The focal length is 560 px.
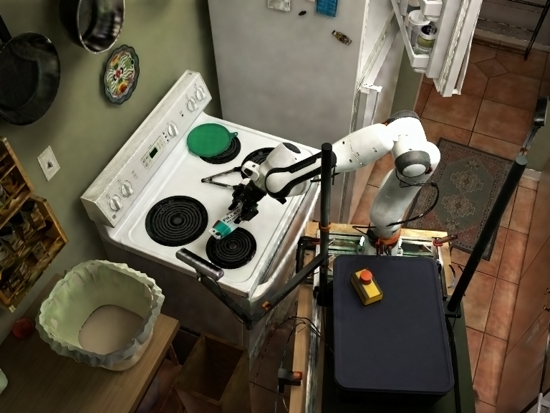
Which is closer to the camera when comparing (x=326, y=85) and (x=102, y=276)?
(x=102, y=276)

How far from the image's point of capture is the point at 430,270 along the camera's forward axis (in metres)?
2.02

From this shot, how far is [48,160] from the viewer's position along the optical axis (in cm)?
182.5

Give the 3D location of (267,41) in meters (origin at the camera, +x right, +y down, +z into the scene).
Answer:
(-0.032, -0.697, 2.382)

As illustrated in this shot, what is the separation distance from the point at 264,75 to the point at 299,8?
41.6cm

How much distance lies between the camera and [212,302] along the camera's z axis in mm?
2209

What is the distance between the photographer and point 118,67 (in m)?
2.02

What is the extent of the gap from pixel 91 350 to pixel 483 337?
1923 millimetres

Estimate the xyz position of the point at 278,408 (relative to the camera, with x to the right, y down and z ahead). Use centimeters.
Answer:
(1.8, 94.2, 262.2)

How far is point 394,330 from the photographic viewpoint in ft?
6.16

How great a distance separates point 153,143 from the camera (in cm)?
218.2

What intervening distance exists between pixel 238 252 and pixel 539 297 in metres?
1.34

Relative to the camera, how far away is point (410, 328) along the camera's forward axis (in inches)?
74.05

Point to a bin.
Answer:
(109, 296)

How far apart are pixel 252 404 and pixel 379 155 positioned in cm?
150.0

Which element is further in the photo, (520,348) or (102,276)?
(520,348)

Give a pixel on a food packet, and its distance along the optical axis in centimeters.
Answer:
(225, 221), 201.8 centimeters

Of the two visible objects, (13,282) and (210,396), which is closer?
(13,282)

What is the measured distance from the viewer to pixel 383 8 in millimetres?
2622

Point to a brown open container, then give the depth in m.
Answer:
(226,362), 2.164 m
